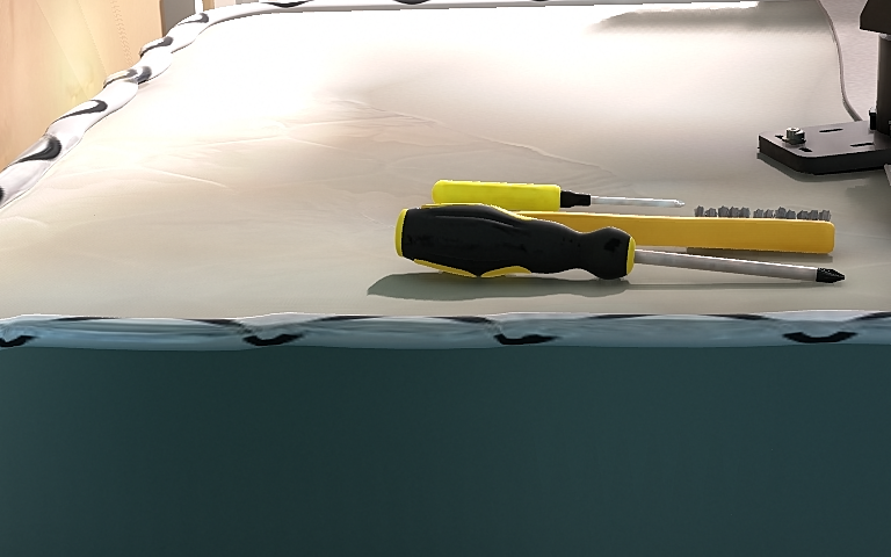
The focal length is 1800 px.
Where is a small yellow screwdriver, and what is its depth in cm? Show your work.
Pixel: (505, 192)
Edge pixels: (431, 193), (685, 204)
Apparent size = √((685 - 431)² + (204 - 193)²) = 254 px
Physical size ≈ 13.6 cm
Distance from the camera = focal length · physical size / apparent size = 1800 · 13.6 / 254 = 96.4 cm
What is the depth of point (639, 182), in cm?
103.9
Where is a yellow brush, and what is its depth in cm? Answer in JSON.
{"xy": [754, 231], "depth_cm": 87.8}
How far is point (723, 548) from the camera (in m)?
0.784
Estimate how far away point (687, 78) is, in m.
1.301
